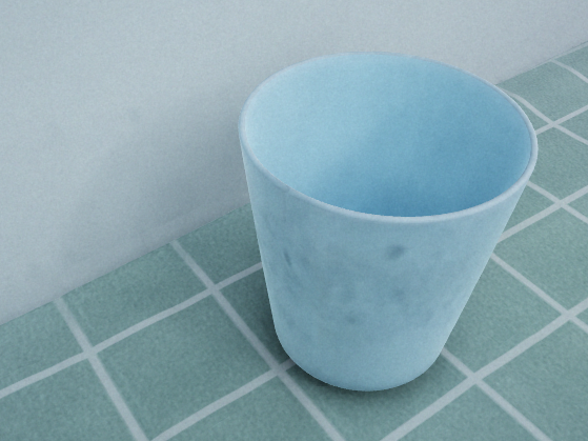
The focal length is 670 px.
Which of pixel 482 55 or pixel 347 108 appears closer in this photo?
pixel 347 108

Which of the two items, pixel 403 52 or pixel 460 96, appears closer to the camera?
pixel 460 96

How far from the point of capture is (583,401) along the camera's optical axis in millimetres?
203

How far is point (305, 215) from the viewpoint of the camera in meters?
0.15

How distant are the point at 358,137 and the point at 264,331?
7.1cm

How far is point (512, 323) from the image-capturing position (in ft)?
0.74

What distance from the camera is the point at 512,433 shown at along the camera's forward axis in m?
0.20

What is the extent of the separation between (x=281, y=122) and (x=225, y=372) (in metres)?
0.08

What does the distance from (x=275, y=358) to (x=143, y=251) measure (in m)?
0.07

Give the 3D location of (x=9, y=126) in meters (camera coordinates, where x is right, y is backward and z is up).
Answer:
(-0.081, -0.188, 0.027)

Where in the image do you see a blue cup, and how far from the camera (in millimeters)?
(413,223), 143 millimeters

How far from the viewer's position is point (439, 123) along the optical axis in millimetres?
203

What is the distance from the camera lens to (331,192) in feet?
0.73

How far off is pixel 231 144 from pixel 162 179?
1.19 inches

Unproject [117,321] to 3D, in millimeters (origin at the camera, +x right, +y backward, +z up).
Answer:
(-59, -222, -34)

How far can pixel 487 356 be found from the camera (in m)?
0.22

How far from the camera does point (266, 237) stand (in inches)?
6.81

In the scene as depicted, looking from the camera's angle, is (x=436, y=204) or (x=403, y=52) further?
(x=403, y=52)
